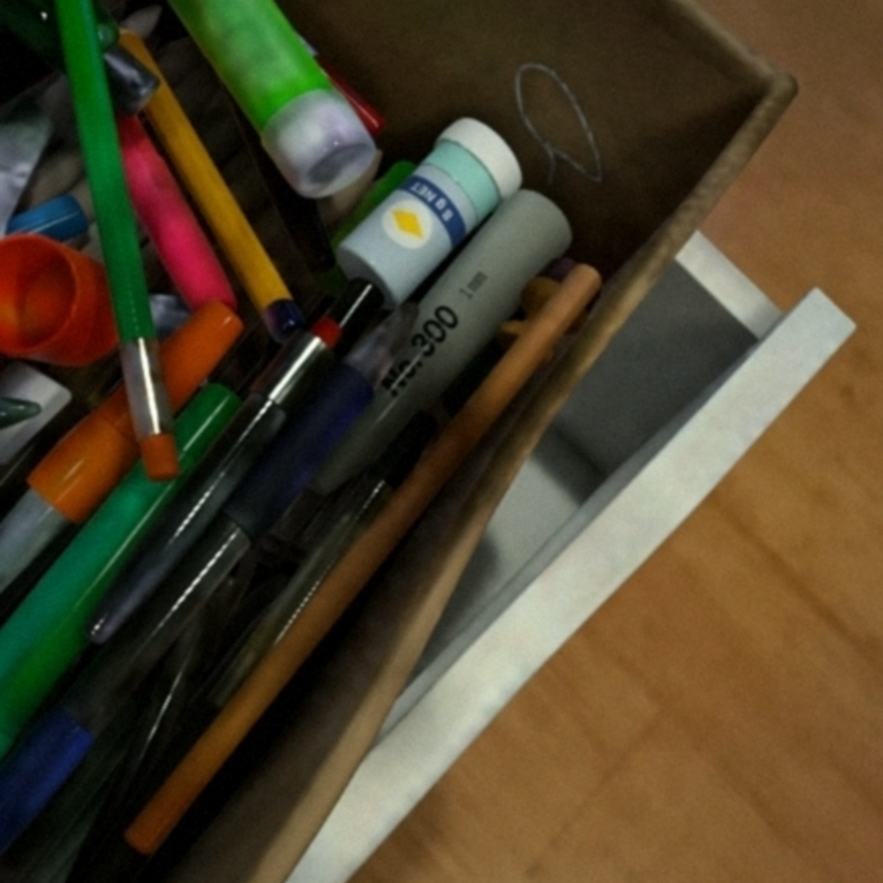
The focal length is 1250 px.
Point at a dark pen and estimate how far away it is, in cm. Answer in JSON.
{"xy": [136, 572], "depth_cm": 23.2}
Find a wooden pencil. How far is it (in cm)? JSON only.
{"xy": [328, 605], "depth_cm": 23.5}
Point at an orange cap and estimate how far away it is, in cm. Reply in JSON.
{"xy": [41, 313], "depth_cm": 26.5}
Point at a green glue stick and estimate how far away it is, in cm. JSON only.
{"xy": [258, 38], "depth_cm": 27.4}
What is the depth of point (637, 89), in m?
0.273
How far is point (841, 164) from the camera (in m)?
0.995
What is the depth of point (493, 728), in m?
0.756
